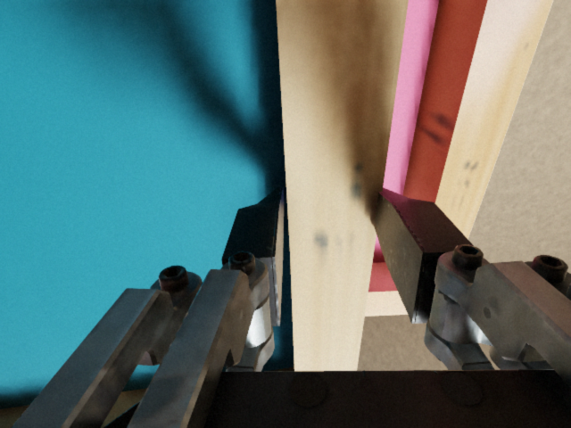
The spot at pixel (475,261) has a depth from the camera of 6.4 centimeters.
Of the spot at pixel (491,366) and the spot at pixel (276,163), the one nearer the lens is the spot at pixel (491,366).
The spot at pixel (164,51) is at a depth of 10.6 centimeters.
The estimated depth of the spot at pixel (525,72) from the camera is 17.1 centimeters.
